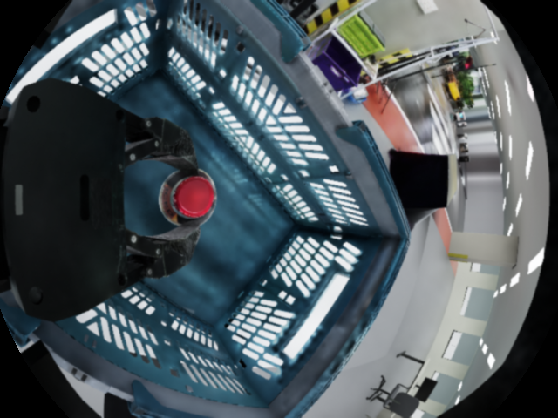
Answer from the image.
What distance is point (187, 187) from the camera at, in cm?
16.4 centimetres

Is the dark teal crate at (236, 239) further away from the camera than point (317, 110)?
yes

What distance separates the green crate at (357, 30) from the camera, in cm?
93.6 centimetres

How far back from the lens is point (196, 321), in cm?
30.0 centimetres

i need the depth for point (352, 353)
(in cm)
17.5 centimetres

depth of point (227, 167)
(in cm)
34.5 centimetres

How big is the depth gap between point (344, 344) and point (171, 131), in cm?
5.6 centimetres

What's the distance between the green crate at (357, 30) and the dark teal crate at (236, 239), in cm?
151.9 centimetres

